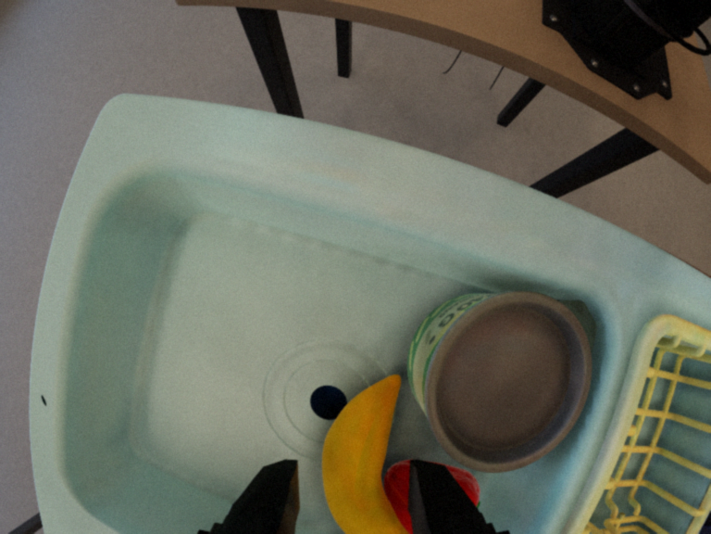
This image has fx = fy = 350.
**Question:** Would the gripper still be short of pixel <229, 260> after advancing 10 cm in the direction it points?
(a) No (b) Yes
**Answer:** a

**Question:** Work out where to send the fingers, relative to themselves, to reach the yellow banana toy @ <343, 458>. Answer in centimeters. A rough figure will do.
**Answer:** Left 1 cm, up 0 cm and forward 1 cm

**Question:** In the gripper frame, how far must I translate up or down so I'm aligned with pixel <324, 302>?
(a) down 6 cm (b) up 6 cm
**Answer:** b

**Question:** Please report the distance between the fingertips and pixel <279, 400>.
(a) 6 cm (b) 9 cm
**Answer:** a

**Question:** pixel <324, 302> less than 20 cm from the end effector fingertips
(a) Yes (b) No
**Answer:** a

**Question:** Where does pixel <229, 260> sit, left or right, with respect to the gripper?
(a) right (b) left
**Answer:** b

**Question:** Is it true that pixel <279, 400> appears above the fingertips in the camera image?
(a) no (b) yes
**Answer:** b

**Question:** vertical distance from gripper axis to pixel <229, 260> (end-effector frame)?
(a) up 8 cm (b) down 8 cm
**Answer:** a

